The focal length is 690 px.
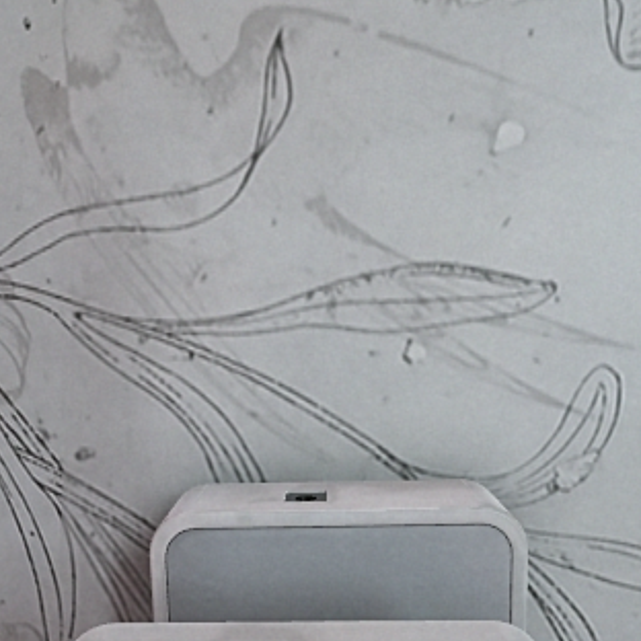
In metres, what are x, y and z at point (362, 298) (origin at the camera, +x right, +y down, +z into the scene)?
(0.008, -0.004, 0.140)

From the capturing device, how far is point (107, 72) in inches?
5.47

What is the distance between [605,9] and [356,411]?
88 millimetres

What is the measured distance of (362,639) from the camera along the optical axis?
3.34 inches

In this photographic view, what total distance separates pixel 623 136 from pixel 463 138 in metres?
0.030

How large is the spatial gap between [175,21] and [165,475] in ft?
0.289

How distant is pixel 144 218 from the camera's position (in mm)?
139

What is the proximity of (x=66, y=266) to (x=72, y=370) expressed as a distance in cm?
2.1

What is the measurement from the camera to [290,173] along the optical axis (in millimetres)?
140

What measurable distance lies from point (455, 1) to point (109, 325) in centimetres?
9.0

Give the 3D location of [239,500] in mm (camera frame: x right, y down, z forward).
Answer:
(-15, 34, 125)

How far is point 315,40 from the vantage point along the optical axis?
13.9 centimetres

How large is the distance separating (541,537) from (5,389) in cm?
11.5

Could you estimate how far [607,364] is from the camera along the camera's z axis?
0.141 metres

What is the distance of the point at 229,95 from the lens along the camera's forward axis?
0.457 ft

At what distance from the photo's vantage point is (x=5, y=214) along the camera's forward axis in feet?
0.457

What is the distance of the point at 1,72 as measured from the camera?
139 millimetres

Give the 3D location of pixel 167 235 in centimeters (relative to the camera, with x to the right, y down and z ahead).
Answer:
(-3.0, -1.6, 14.0)
